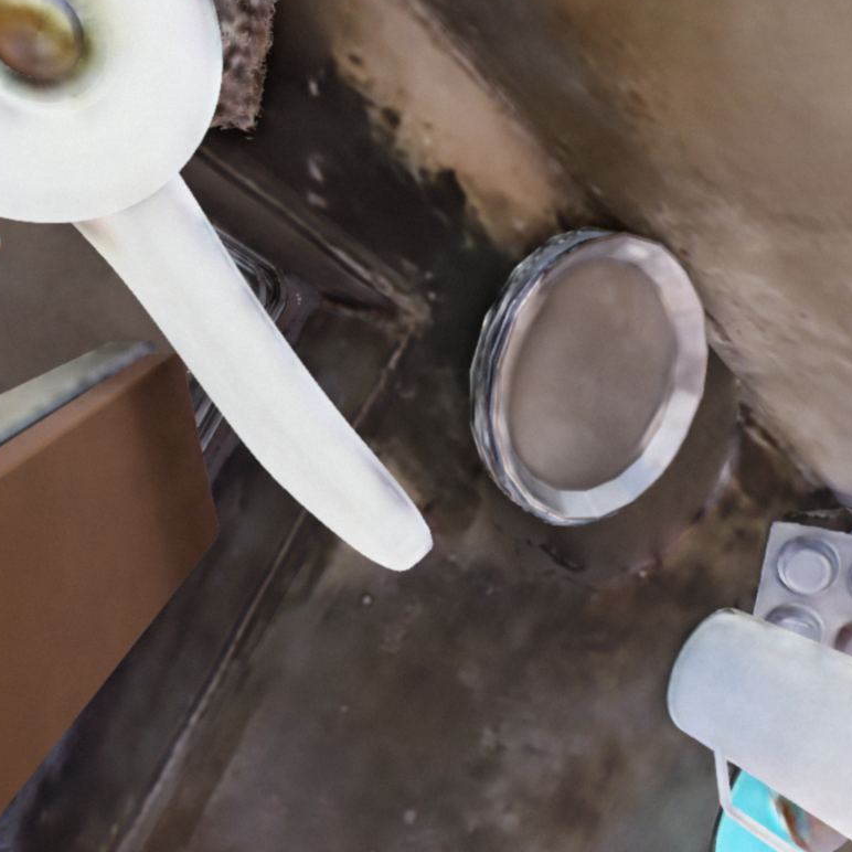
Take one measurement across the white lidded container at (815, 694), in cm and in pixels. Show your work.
Actual span ≈ 18.3 cm
Edge pixels: (766, 844), (850, 655)
Span in the image = √((850 - 766)² + (844 - 655)²) = 207 px
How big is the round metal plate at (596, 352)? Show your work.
Actual span ≈ 20.5 cm
Edge pixels: (553, 516), (648, 238)
Span in the image = √((648 - 553)² + (516 - 238)²) = 294 px
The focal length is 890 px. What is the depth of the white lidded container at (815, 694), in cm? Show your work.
Distance from the camera = focal length · actual span / span in the image = 890 · 18.3 / 207 = 78.7 cm
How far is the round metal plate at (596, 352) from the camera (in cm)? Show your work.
Distance from the camera = focal length · actual span / span in the image = 890 · 20.5 / 294 = 62.1 cm
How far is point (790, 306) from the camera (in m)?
0.624
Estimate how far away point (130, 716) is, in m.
0.553
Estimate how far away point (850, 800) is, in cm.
74.4
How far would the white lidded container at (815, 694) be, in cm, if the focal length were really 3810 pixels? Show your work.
Distance from the camera = focal length · actual span / span in the image = 3810 · 18.3 / 207 = 336.8 cm
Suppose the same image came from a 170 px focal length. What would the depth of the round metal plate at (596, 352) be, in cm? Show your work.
Distance from the camera = focal length · actual span / span in the image = 170 · 20.5 / 294 = 11.9 cm
